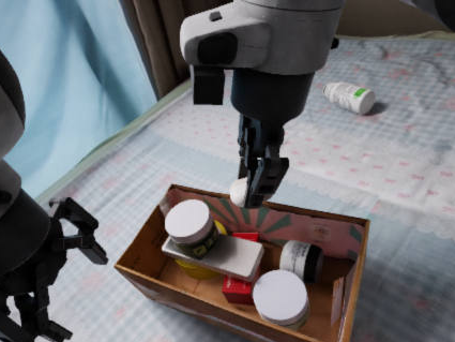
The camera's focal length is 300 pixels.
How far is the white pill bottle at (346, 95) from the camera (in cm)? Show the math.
Physical size ≈ 9.0 cm
Opposite edges: (331, 90), (373, 104)
Apparent size = √((373 − 331)² + (104 − 90)²) = 44 px
Distance = focal length × physical size / apparent size = 300 × 9.0 / 44 = 61.4 cm
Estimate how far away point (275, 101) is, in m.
0.269
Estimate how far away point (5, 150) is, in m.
0.163
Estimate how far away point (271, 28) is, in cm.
22.6
